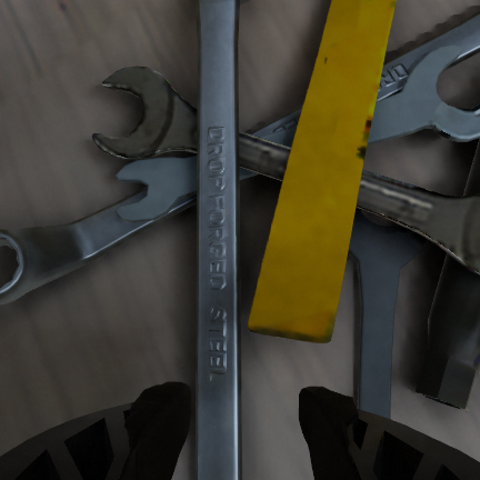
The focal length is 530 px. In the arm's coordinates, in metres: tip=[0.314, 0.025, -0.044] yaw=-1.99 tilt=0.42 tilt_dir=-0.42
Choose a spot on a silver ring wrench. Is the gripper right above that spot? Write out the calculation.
Silver ring wrench: pixel (222, 420)
Going straight down, the gripper lands at: (236, 406)
Gap right in the image ~ -0.004 m
Gap up in the image ~ -0.004 m
Image right, in the arm's axes = (cos(yaw), sin(yaw)) = (cos(-1.99), sin(-1.99)) = (-0.407, -0.913)
Image up, in the arm's axes = (-sin(yaw), cos(yaw)) = (0.913, -0.407)
Move = gap right * image right + gap up * image up = -0.004 * (-0.407, -0.913) + (-0.004) * (0.913, -0.407) = (-0.002, 0.005) m
Target = tip + move = (0.314, 0.025) + (-0.002, 0.005) = (0.312, 0.030) m
Length of the move = sqrt((-0.002)**2 + 0.005**2) = 0.005 m
Lined up (within 0.02 m)? 0.005 < 0.02, so yes
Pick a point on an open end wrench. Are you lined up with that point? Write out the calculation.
Open end wrench: pixel (418, 116)
Going straight down, the gripper lands at: (236, 406)
Gap right in the image ~ 0.061 m
Gap up in the image ~ 0.094 m
Image right, in the arm's axes = (cos(yaw), sin(yaw)) = (cos(-1.99), sin(-1.99)) = (-0.407, -0.913)
Image up, in the arm's axes = (-sin(yaw), cos(yaw)) = (0.913, -0.407)
Move = gap right * image right + gap up * image up = 0.061 * (-0.407, -0.913) + 0.094 * (0.913, -0.407) = (0.061, -0.094) m
Target = tip + move = (0.314, 0.025) + (0.061, -0.094) = (0.375, -0.069) m
Length of the move = sqrt(0.061**2 + (-0.094)**2) = 0.112 m
Lined up (within 0.02 m)? 0.112 >= 0.02, so no
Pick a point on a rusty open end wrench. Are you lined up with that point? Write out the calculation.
Rusty open end wrench: pixel (451, 229)
Going straight down, the gripper lands at: (236, 406)
Gap right in the image ~ 0.065 m
Gap up in the image ~ 0.053 m
Image right, in the arm's axes = (cos(yaw), sin(yaw)) = (cos(-1.99), sin(-1.99)) = (-0.407, -0.913)
Image up, in the arm's axes = (-sin(yaw), cos(yaw)) = (0.913, -0.407)
Move = gap right * image right + gap up * image up = 0.065 * (-0.407, -0.913) + 0.053 * (0.913, -0.407) = (0.022, -0.081) m
Target = tip + move = (0.314, 0.025) + (0.022, -0.081) = (0.336, -0.056) m
Length of the move = sqrt(0.022**2 + (-0.081)**2) = 0.084 m
Lined up (within 0.02 m)? 0.084 >= 0.02, so no
